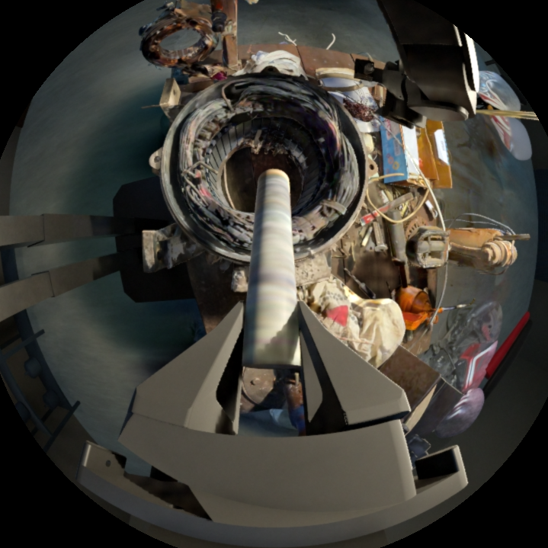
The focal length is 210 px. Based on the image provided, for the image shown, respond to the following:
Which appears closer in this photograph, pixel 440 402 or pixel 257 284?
pixel 257 284

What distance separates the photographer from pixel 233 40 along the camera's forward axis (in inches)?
7.42

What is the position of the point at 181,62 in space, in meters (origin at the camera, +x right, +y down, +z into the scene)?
(-0.178, -0.388, 0.206)

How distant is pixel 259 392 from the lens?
43.7cm

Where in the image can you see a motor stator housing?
(329, 135)

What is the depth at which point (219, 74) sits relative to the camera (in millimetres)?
277

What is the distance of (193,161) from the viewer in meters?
0.200

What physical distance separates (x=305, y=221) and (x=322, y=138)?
11.8cm

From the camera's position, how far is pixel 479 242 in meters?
0.226

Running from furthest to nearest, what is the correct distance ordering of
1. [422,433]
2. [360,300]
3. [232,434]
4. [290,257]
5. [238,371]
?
[360,300], [422,433], [290,257], [238,371], [232,434]

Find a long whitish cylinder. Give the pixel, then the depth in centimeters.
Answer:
[267,334], 9.0 centimeters

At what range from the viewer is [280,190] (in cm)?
14.7

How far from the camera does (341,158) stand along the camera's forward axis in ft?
0.689

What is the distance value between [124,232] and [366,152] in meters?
0.583

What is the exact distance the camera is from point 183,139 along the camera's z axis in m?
0.178

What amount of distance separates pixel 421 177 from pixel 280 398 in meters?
0.593

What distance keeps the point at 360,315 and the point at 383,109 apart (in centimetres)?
33.2

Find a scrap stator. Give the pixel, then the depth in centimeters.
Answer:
(177, 58), 19.3 centimeters

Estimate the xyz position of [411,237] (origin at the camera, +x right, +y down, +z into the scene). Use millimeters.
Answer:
(219, -57, 273)

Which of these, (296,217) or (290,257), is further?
(296,217)
